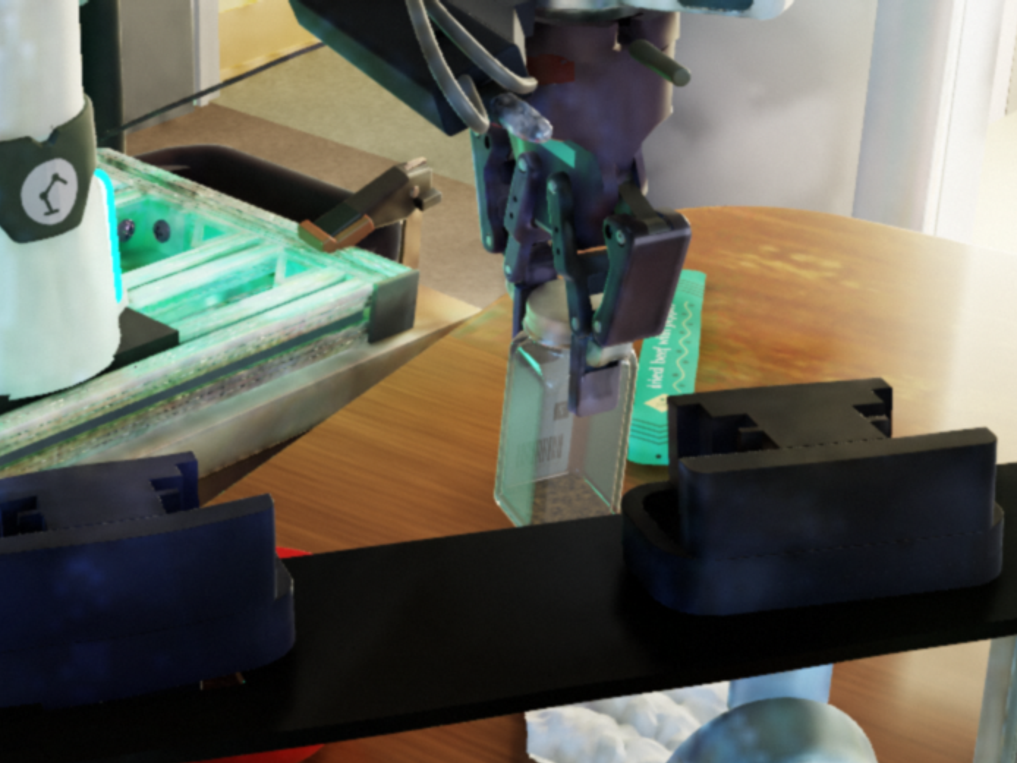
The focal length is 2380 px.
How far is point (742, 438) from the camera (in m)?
0.617
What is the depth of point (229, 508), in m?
0.576
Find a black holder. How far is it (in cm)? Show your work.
Location: (919, 503)
Opposite edges: (620, 510), (994, 479)
Apparent span = √((994 - 620)² + (510 - 479)²) = 375 px
Actual span ≈ 9.7 cm
Depth = focal length × actual span / apparent span = 2380 × 9.7 / 375 = 61.6 cm
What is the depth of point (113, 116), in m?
1.608
